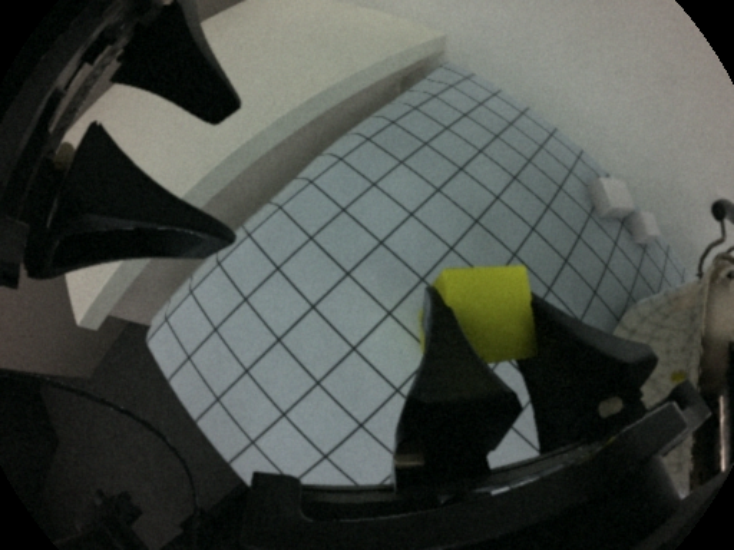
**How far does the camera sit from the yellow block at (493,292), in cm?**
It's 9.5 cm away.

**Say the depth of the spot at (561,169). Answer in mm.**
Estimated at 262 mm.

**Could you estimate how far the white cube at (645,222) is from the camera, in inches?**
I'd say 8.3 in.

